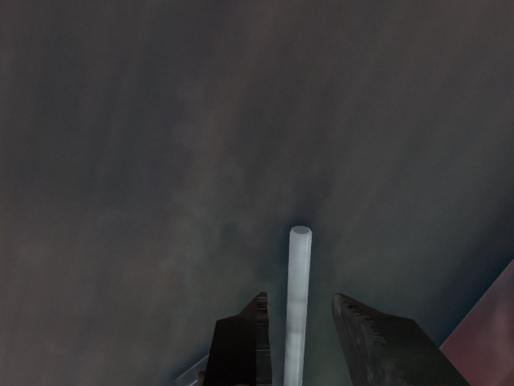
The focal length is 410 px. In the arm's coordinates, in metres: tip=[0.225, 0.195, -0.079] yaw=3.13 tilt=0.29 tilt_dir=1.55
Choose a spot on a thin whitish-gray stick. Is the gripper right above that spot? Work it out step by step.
Thin whitish-gray stick: pixel (293, 374)
Spot straight below the gripper: (297, 289)
Offset right in the picture ~ -0.001 m
Offset up in the picture ~ -0.032 m
Picture right, in the arm's axes = (cos(yaw), sin(yaw)) = (cos(3.13), sin(3.13)) = (-1.000, 0.012)
Picture up, in the arm's axes = (-sin(yaw), cos(yaw)) = (-0.012, -1.000)
Move = offset right * picture right + offset up * picture up = -0.001 * (-1.000, 0.012) + (-0.032) * (-0.012, -1.000) = (0.001, 0.032) m
Goal = tip + move = (0.225, 0.195) + (0.001, 0.032) = (0.226, 0.227) m
Length of the move = sqrt(0.001**2 + 0.032**2) = 0.032 m
Lined up (within 0.02 m)? 0.032 >= 0.02, so no
